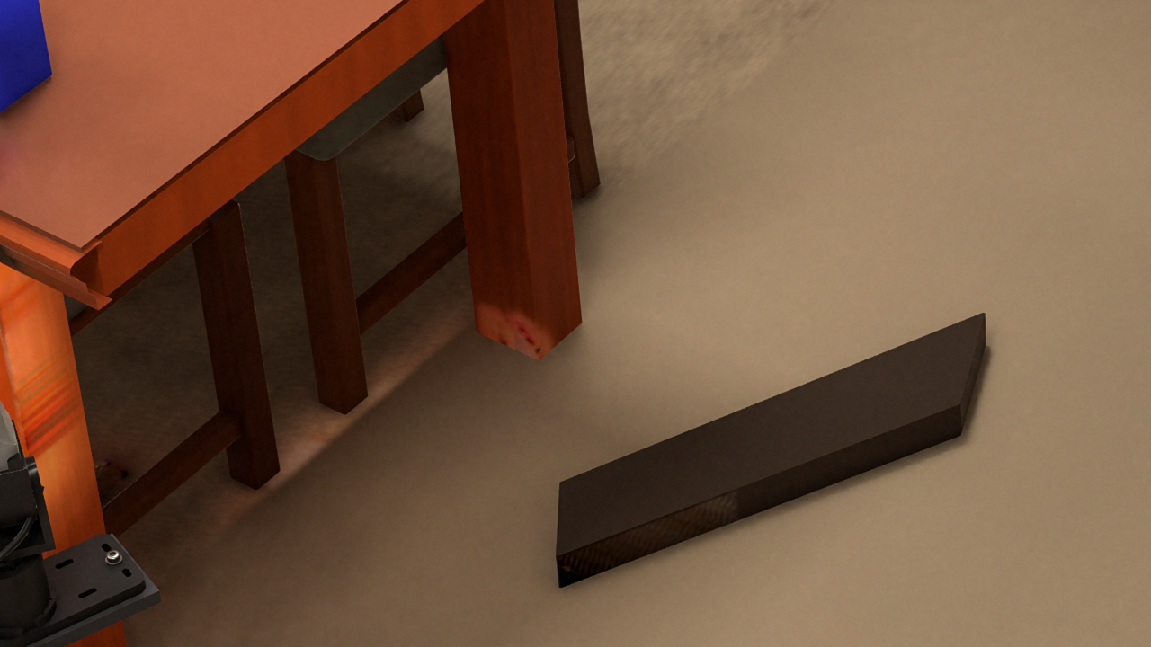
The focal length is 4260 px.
1. Longest visible extent of the dark plank?
A. 0.44 meters B. 0.21 meters C. 0.10 meters
A
2. Please tell me the depth of the dark plank as seen from the camera.
A. 5.87 meters B. 3.98 meters
B
